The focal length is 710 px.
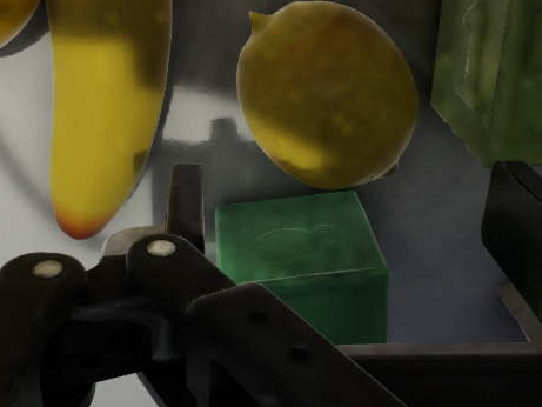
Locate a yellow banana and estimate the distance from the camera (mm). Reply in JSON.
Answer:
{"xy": [127, 31], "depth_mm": 198}

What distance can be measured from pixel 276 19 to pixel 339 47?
22 mm

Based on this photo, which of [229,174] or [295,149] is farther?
[229,174]

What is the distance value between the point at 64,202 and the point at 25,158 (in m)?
0.032

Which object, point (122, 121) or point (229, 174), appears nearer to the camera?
point (122, 121)

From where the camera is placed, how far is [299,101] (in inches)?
7.88

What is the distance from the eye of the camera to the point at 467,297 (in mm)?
303

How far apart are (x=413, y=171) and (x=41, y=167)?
0.139m

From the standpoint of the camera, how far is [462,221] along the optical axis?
28.4cm

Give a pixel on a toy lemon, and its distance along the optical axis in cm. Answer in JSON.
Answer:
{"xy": [353, 112], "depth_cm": 20.1}

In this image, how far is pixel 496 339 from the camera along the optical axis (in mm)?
316

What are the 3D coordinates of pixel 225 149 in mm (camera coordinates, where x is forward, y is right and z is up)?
(259, -17, 20)

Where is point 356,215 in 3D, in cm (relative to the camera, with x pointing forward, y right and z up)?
(25.7, 3.0, -0.4)

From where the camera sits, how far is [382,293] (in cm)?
23.0

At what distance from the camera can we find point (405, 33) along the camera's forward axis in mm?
245

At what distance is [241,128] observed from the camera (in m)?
0.256

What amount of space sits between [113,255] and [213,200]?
14.3 centimetres

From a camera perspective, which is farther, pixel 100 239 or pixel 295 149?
pixel 100 239

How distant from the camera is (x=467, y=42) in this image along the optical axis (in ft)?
0.748
